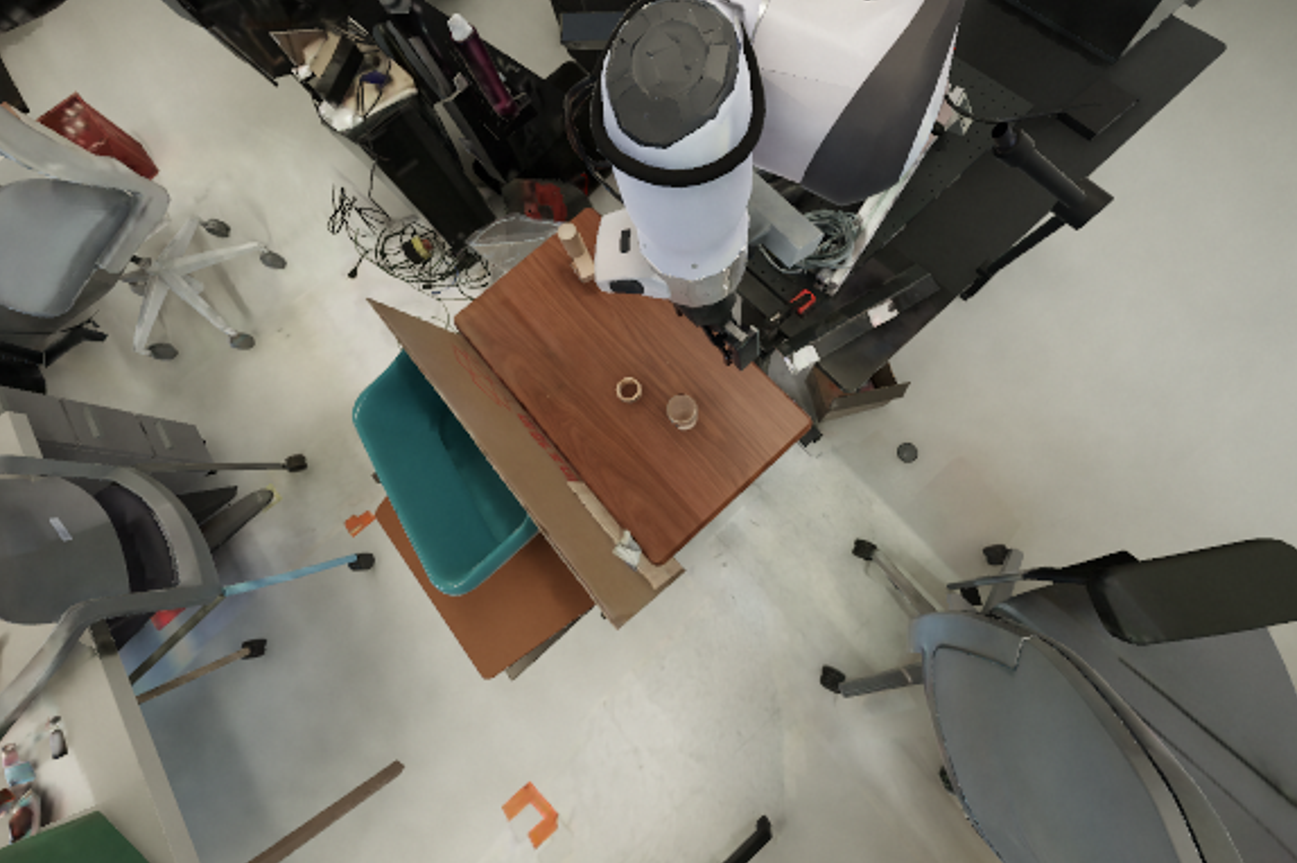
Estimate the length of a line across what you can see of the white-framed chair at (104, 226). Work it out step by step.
Actual size ≈ 49.0 cm
Edge pixels: (58, 315), (134, 172)
Size in the image = √((134 − 58)² + (315 − 172)²) = 162 px
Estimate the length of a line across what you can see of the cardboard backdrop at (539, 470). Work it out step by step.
Actual size ≈ 60.7 cm
Edge pixels: (403, 311), (651, 600)
Size in the image = √((651 − 403)² + (600 − 311)²) = 381 px
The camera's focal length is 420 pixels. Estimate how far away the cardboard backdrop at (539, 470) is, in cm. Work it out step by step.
Distance from the camera = focal length × actual size / size in the image = 420 × 60.7 / 381 = 66.9 cm
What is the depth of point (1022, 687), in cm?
55.5
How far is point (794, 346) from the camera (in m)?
0.742
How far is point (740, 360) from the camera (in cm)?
45.4
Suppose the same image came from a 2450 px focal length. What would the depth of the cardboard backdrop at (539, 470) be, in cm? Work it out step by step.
Distance from the camera = focal length × actual size / size in the image = 2450 × 60.7 / 381 = 390.3 cm
